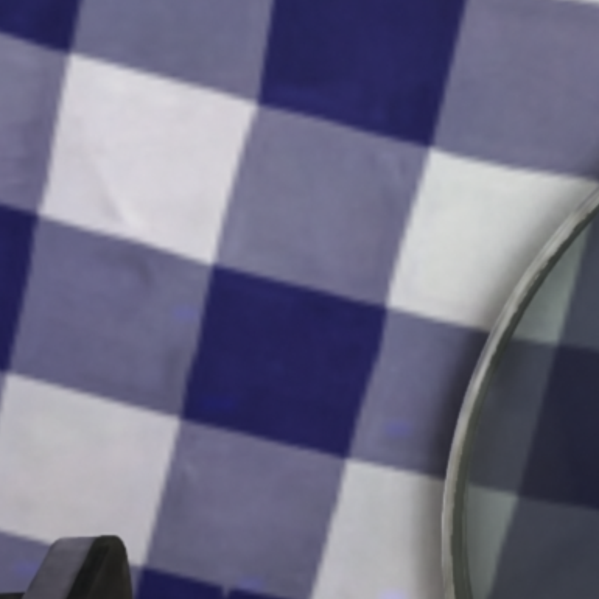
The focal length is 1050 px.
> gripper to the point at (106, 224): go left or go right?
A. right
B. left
B
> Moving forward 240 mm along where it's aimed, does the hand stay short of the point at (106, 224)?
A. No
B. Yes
A
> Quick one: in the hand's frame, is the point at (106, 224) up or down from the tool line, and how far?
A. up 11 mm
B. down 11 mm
B
